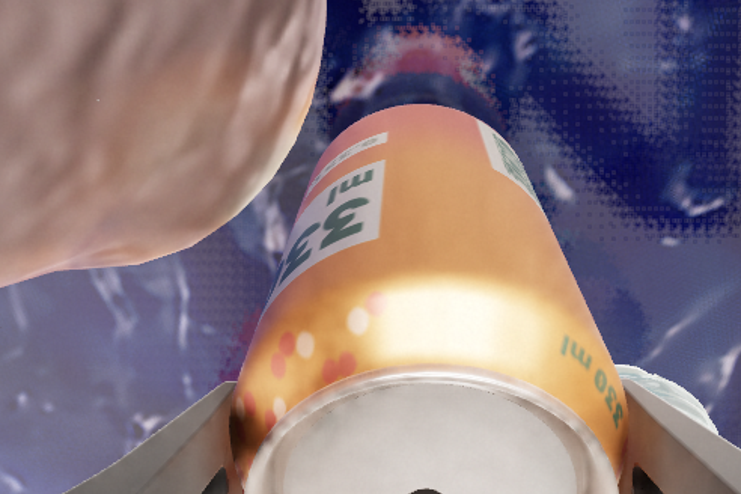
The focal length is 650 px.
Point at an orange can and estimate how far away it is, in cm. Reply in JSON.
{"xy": [354, 395], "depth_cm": 9.0}
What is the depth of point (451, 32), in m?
0.189
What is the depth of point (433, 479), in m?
0.097
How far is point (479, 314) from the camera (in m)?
0.090
